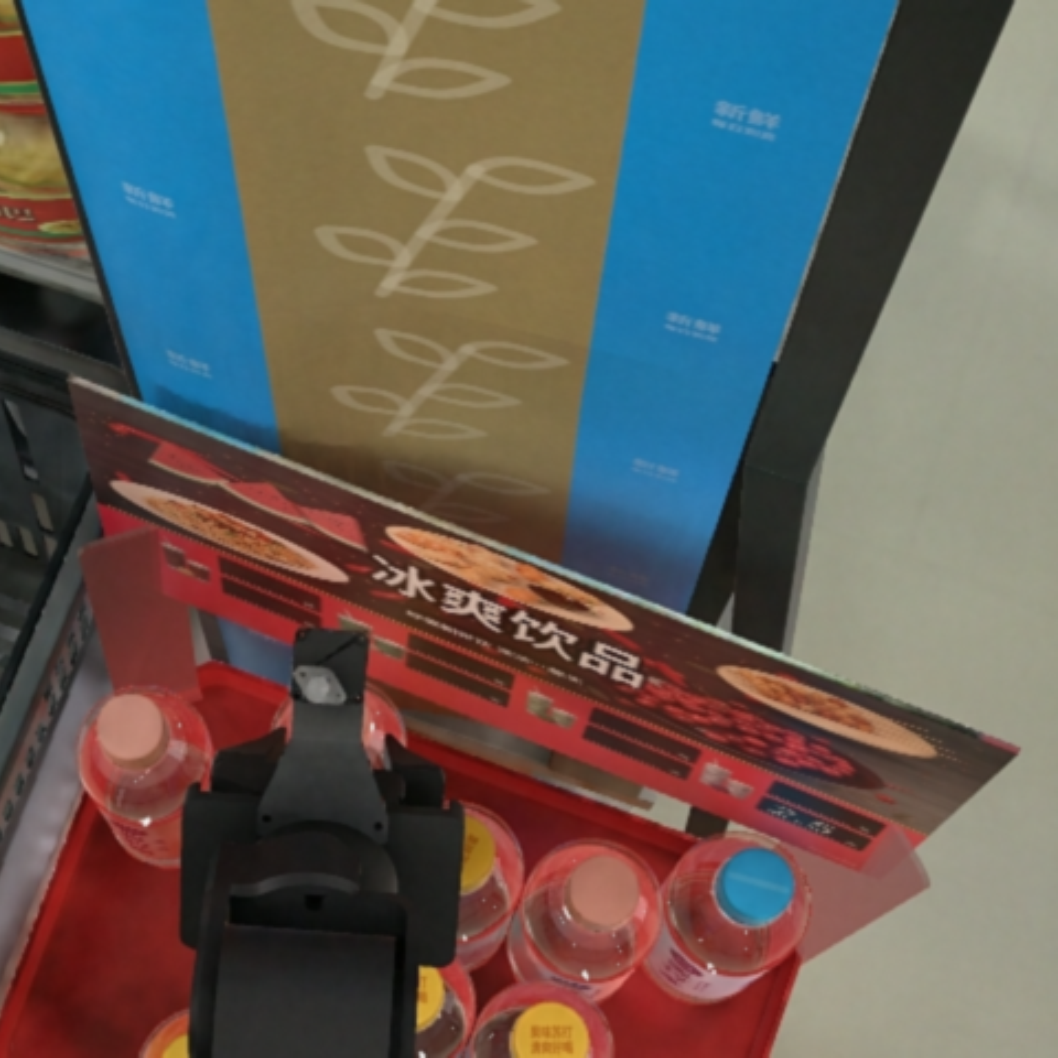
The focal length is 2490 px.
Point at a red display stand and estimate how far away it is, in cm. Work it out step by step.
Position in the image: (547, 655)
Edge pixels: (102, 537), (921, 860)
Apparent span = √((921 - 102)² + (860 - 537)²) = 880 px
Actual span ≈ 33.4 cm
Depth = focal length · actual span / apparent span = 2490 · 33.4 / 880 = 94.5 cm
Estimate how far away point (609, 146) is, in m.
0.626
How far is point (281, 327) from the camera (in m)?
0.781
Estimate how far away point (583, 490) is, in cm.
89.4
